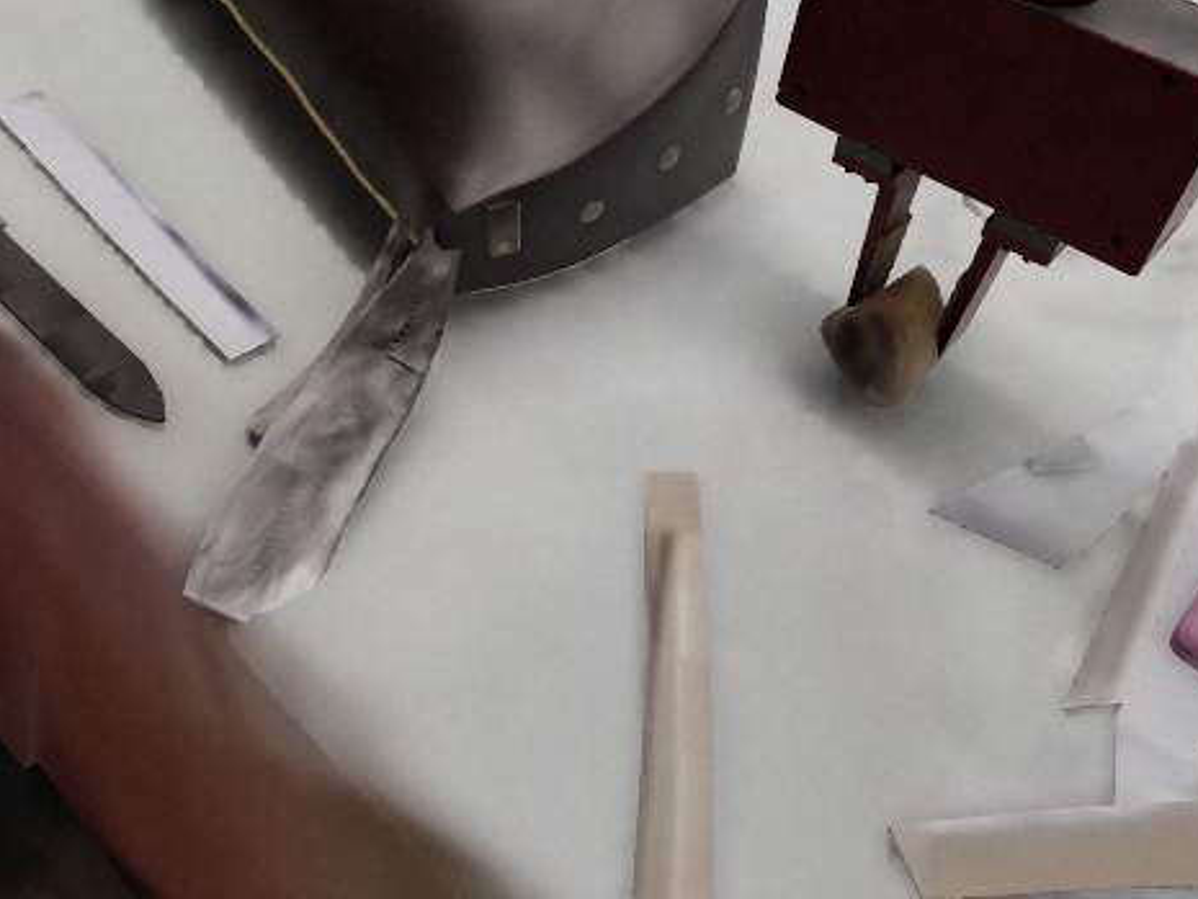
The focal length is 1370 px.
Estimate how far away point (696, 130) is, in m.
0.585
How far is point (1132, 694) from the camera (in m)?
0.455
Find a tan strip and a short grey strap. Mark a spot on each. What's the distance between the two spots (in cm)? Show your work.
Tan strip: pixel (1060, 864), depth ≈ 41.4 cm
Short grey strap: pixel (297, 542), depth ≈ 48.3 cm
Gap in the image plane ≈ 25.2 cm
Depth gap = 48.3 - 41.4 = 6.9 cm
Total distance = √(gap in the image plane² + depth gap²) = √(25.2² + 6.9²) = 26.1 cm
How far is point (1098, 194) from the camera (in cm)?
44.9
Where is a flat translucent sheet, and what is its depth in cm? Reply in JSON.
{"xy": [1106, 472], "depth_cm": 52.3}
